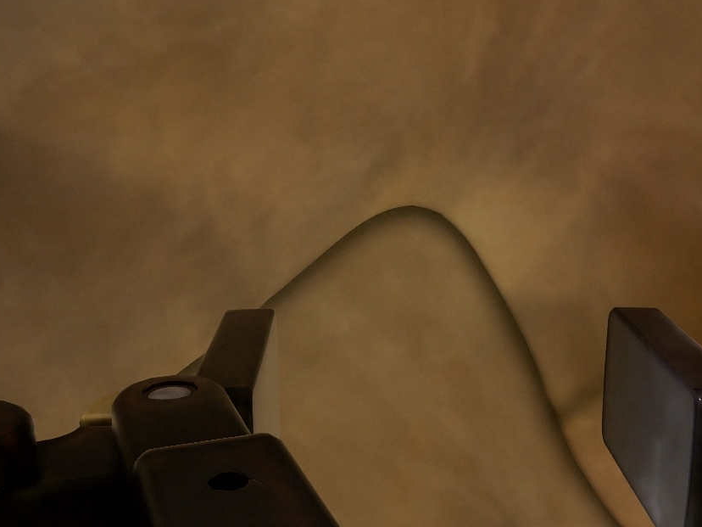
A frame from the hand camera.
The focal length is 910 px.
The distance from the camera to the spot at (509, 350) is 26.2 centimeters.
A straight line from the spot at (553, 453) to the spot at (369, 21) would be 14.3 centimeters long.
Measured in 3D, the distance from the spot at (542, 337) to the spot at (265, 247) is 8.1 centimeters.
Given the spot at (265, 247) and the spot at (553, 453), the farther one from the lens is the spot at (553, 453).
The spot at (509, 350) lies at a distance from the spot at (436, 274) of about 3.0 centimeters.
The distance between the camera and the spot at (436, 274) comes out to 26.6 centimeters.
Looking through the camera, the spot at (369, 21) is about 16.2 centimeters away.
